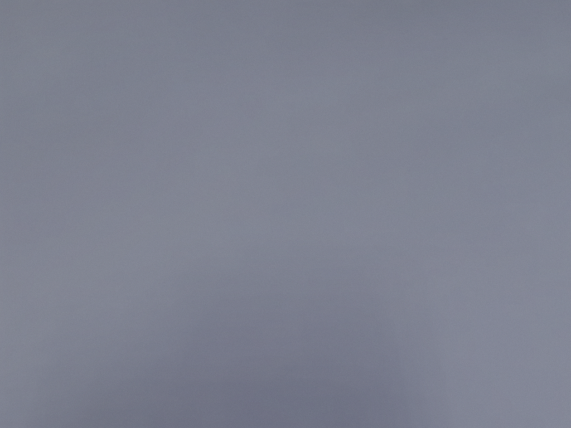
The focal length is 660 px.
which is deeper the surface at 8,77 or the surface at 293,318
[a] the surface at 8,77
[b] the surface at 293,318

a

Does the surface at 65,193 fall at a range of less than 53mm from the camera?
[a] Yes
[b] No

b

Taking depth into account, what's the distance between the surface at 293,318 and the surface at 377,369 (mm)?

17mm.

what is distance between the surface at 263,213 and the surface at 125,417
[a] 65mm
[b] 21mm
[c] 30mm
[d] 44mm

d

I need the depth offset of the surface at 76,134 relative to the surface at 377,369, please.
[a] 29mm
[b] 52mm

a

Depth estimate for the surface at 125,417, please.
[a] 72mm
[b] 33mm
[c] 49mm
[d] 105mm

d

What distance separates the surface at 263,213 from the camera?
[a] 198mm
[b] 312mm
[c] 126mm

c

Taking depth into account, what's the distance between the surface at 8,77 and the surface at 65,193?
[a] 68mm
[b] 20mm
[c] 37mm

c

